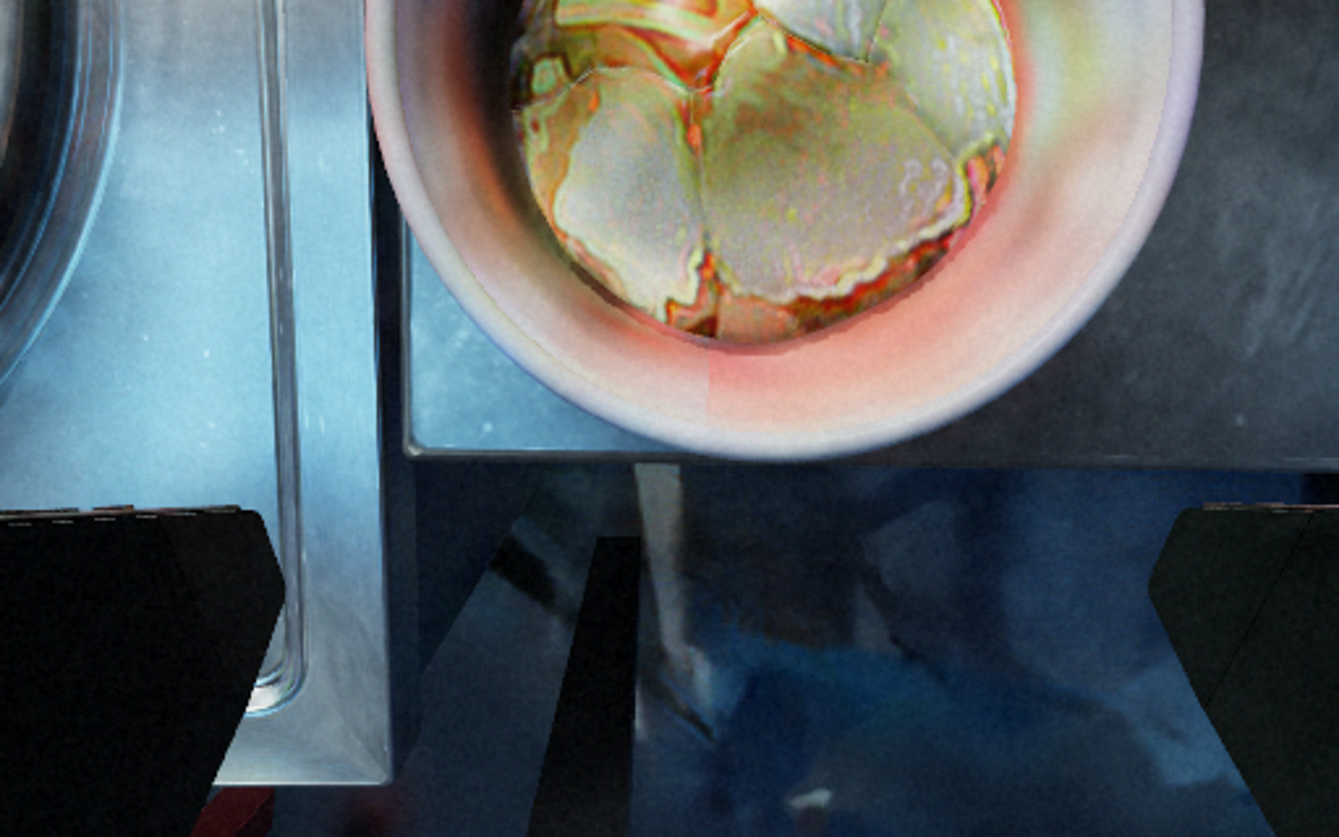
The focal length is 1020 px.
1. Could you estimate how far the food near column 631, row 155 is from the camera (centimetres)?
23.3
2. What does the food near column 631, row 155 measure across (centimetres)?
3.8
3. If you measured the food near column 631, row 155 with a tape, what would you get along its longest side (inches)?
2.2
